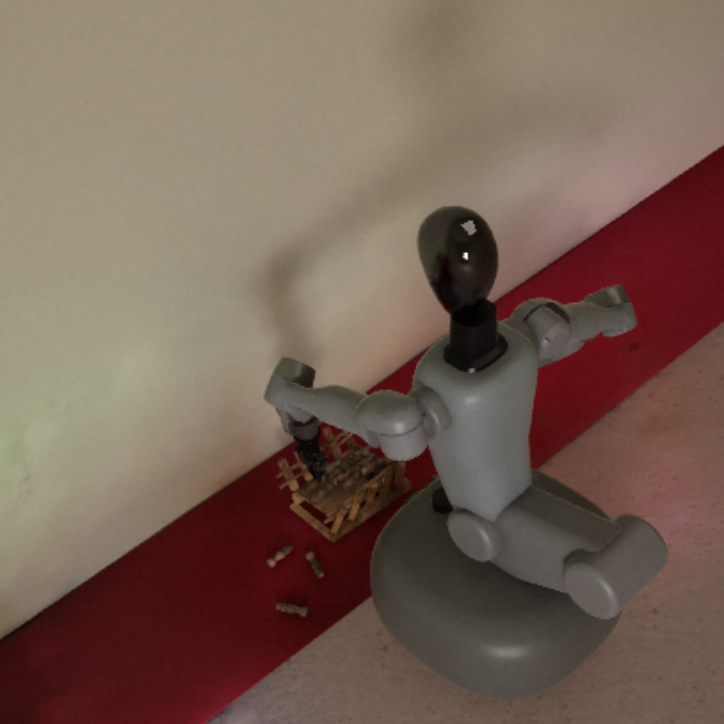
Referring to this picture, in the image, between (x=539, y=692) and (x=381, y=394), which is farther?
(x=539, y=692)

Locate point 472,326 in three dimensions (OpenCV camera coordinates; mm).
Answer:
(225, -73, 3066)

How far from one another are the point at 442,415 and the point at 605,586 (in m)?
0.492

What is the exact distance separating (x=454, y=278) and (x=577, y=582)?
2.348 feet

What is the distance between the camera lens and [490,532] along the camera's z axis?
3345 millimetres

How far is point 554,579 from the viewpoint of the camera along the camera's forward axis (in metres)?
3.303

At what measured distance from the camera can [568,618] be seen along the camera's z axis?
3.358m

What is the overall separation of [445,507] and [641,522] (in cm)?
53.8

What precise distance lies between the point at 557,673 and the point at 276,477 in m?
0.933

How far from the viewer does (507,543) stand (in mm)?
3364

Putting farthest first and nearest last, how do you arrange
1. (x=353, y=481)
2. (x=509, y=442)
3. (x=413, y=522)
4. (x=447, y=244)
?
(x=353, y=481), (x=413, y=522), (x=509, y=442), (x=447, y=244)

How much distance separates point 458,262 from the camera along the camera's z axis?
2953 mm

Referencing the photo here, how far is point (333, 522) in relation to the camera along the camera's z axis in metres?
3.839

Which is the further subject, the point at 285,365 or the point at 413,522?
the point at 413,522

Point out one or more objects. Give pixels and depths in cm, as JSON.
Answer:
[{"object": "wooden cart", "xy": [340, 506], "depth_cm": 380.0}]

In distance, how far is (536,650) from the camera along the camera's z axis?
332.6 centimetres

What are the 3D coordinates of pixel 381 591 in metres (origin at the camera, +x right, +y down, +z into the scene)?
(0.045, 0.533, 3.503)

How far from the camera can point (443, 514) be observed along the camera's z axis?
3.582 m
